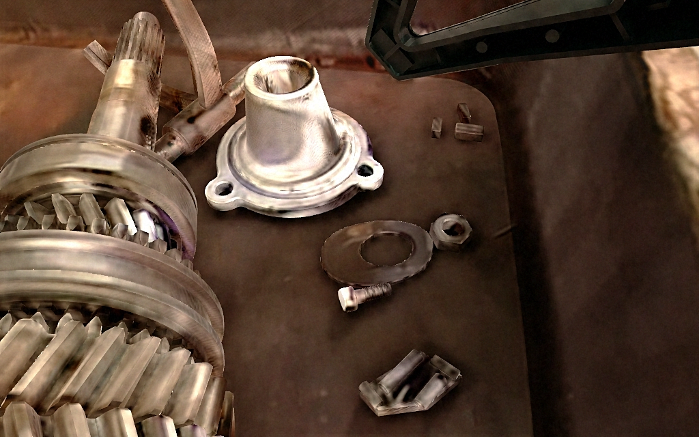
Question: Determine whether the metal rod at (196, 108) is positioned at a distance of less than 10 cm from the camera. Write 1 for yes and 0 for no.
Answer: 0

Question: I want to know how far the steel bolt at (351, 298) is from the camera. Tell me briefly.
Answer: Around 21.4 cm.

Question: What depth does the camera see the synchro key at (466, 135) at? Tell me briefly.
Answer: The depth is 28.8 cm.

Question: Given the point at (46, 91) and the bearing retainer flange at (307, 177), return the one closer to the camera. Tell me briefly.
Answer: Closer: the bearing retainer flange at (307, 177)

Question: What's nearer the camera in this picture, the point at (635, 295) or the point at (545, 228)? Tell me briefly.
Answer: The point at (635, 295) is closer.

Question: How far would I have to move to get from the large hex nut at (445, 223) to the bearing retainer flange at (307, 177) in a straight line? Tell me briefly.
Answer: 6.8 cm or so.

